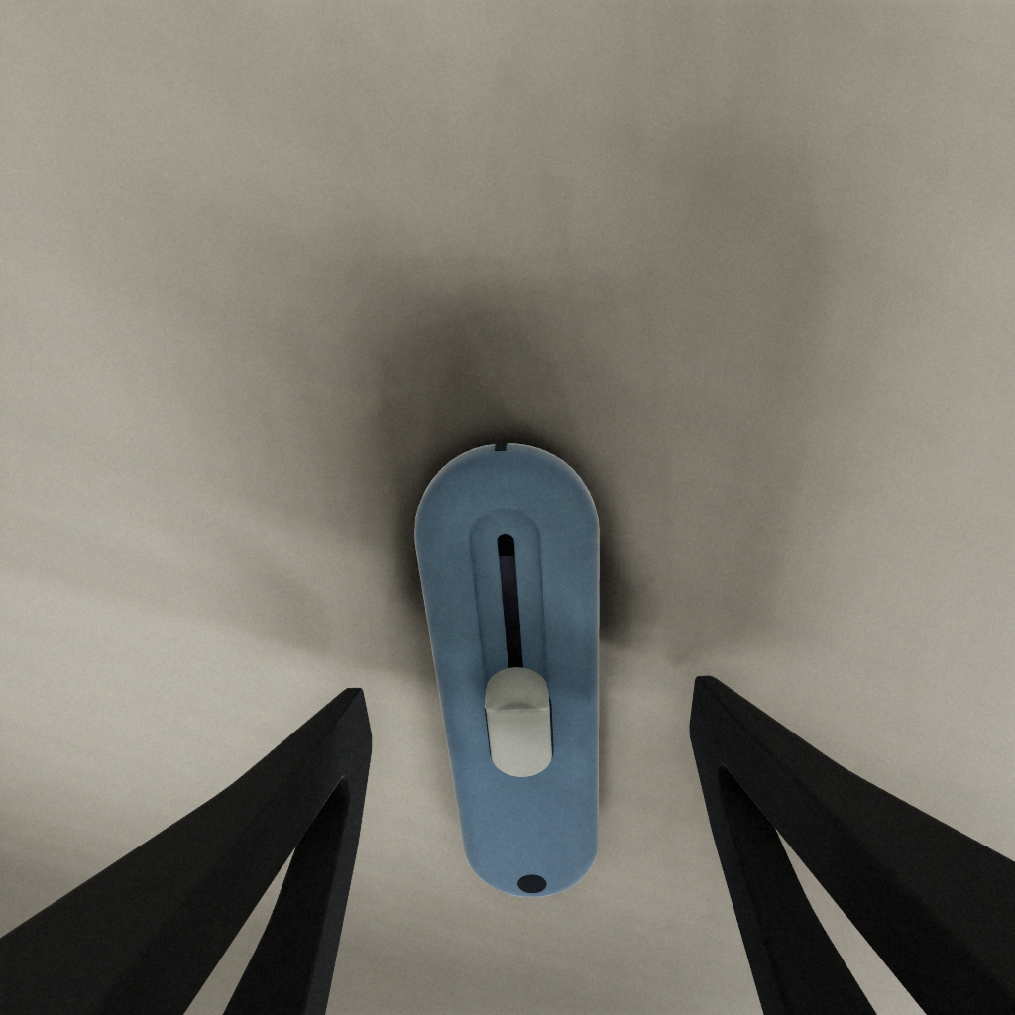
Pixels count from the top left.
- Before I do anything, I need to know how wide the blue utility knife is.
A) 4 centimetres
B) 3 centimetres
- B
